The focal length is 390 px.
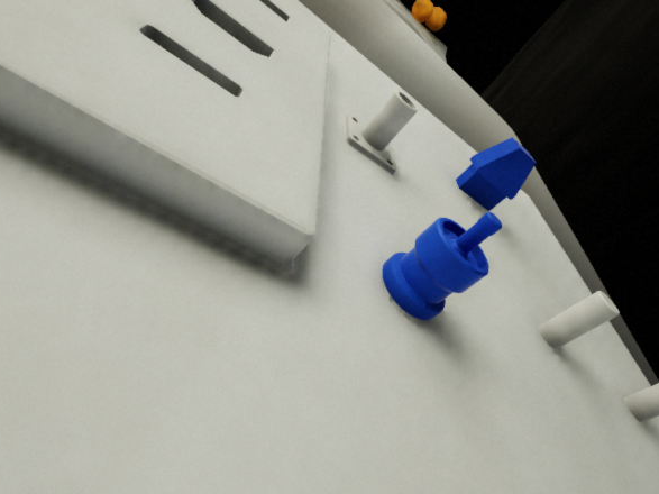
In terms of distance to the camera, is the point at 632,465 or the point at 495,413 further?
the point at 632,465

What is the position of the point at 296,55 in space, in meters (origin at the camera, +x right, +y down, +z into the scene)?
(-0.008, -0.049, 0.102)

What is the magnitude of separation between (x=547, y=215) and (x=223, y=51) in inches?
11.12

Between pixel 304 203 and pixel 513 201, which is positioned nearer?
pixel 304 203

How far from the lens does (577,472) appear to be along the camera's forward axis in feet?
0.238

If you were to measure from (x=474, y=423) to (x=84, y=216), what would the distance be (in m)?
0.063

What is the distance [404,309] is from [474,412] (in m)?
0.021

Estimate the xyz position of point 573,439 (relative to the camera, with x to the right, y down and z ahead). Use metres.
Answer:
(0.053, 0.041, 0.079)

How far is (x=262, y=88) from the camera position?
7.6cm

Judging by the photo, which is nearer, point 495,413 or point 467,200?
point 495,413

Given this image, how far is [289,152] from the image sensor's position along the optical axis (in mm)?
67

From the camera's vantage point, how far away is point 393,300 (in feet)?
0.236

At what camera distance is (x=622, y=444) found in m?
0.093

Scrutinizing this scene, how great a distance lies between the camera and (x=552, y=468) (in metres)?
0.068

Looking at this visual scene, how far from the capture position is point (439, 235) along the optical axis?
2.59 inches

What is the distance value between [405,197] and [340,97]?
4.4 centimetres

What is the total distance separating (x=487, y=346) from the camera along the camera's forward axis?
83 mm
